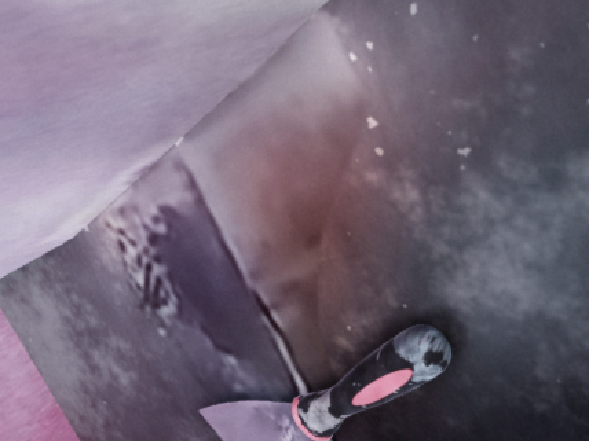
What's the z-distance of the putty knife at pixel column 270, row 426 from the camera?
approximately 47.3 cm
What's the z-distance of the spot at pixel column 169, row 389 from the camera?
approximately 53.9 cm
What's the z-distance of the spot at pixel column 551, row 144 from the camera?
approximately 29.9 cm
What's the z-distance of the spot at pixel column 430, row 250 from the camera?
approximately 35.5 cm
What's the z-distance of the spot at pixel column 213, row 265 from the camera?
approximately 45.3 cm
